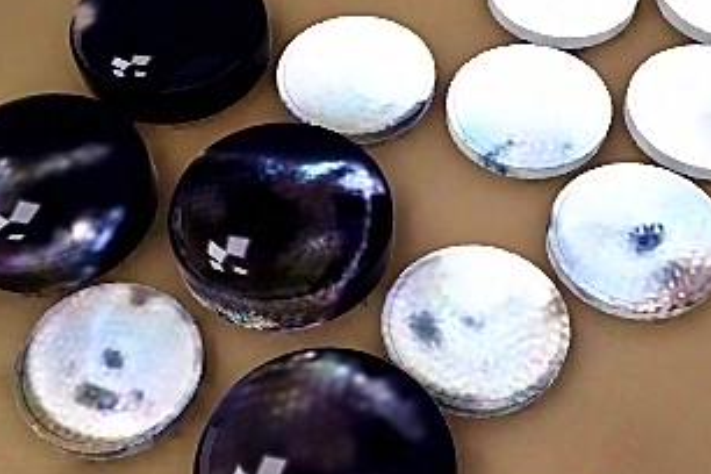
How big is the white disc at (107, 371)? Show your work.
Actual size ≈ 4.9 cm
Opposite edges: (23, 414), (197, 327)
Size in pixels = sqrt((197 - 23)^2 + (414 - 327)^2) = 195 px
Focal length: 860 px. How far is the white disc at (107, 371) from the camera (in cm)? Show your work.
Depth = focal length * actual size / size in pixels = 860 * 4.9 / 195 = 21.6 cm
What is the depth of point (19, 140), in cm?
24.2
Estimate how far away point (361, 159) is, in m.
0.241
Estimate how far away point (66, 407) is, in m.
0.222
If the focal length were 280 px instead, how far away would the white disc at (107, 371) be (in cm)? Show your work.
Depth = focal length * actual size / size in pixels = 280 * 4.9 / 195 = 7.0 cm
